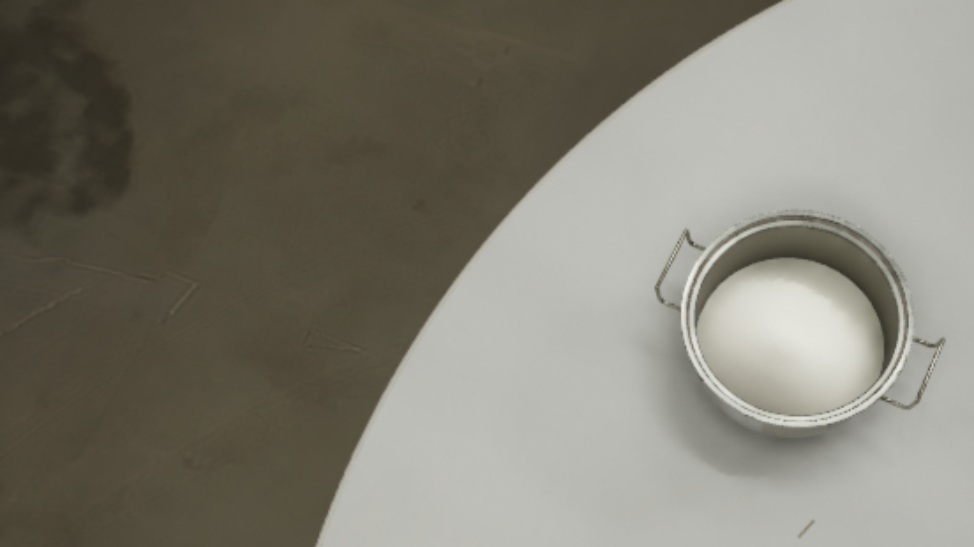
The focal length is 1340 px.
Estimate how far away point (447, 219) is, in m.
1.449
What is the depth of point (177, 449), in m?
1.387
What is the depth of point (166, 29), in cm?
155.0
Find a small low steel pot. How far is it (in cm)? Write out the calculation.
Position in the image: (807, 332)
Edge pixels: (686, 350), (908, 289)
Apparent size = √((908 − 686)² + (350 − 289)²) = 230 px
Actual size ≈ 9.9 cm
Depth = focal length × actual size / apparent size = 1340 × 9.9 / 230 = 57.7 cm
